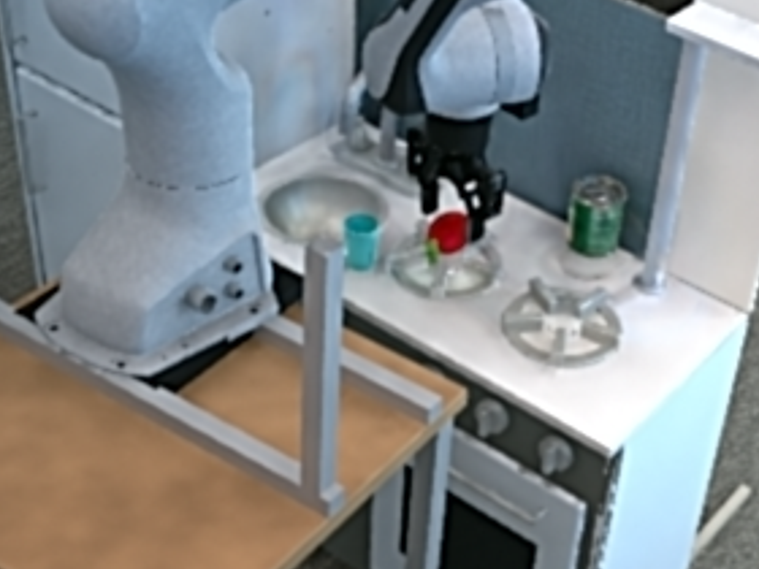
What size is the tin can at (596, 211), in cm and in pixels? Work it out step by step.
Actual size: about 9.7 cm
Opposite edges: (591, 256), (600, 176)
Size in the image = sqrt((600 - 591)^2 + (256 - 176)^2) = 81 px
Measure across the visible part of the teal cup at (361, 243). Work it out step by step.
Actual size: about 6.3 cm
Opposite edges: (361, 214), (361, 270)
Size in the image = 270 - 214 = 56 px
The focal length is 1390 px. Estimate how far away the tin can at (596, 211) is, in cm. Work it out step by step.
Depth = focal length * actual size / size in the image = 1390 * 9.7 / 81 = 166.5 cm
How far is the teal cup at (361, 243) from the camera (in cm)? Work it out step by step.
Depth = focal length * actual size / size in the image = 1390 * 6.3 / 56 = 156.4 cm
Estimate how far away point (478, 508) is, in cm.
159.1
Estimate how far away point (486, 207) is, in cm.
150.8
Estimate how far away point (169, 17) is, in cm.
106.7
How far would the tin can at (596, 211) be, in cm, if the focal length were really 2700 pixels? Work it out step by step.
Depth = focal length * actual size / size in the image = 2700 * 9.7 / 81 = 323.3 cm
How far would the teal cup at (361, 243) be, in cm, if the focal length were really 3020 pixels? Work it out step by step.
Depth = focal length * actual size / size in the image = 3020 * 6.3 / 56 = 339.8 cm
